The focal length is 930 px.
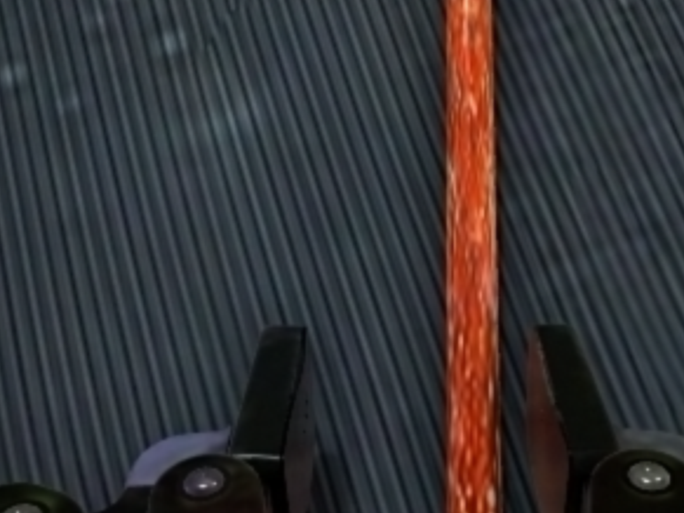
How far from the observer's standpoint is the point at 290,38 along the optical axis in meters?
0.182

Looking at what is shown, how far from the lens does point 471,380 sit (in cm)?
14.9

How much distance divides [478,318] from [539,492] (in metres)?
0.032

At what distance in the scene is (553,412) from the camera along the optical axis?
0.115m

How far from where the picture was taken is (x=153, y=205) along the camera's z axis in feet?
0.566

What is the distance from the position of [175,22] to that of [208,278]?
0.054m

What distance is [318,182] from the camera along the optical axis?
17.1 centimetres

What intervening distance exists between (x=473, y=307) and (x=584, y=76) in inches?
2.12

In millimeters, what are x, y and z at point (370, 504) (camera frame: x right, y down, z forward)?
(5, 41, 152)

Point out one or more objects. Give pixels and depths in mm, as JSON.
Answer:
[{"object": "orange straw", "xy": [471, 412], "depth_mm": 147}]

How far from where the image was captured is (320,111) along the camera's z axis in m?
0.176

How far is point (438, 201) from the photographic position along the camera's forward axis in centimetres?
16.8

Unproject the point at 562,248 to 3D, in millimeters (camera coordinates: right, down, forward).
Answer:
(40, -1, 164)

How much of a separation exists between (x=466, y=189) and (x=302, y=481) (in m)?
0.059

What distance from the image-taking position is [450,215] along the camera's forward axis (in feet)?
0.526
